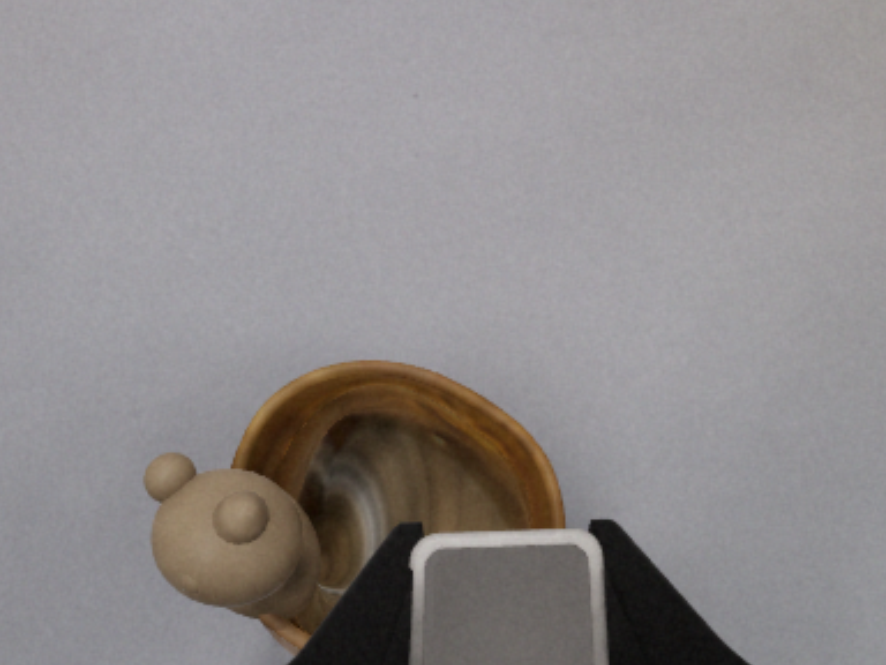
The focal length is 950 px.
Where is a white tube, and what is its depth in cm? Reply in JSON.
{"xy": [529, 636], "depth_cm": 10.6}
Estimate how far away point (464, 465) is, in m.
0.279
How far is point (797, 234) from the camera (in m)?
0.329
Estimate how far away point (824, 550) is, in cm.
28.3
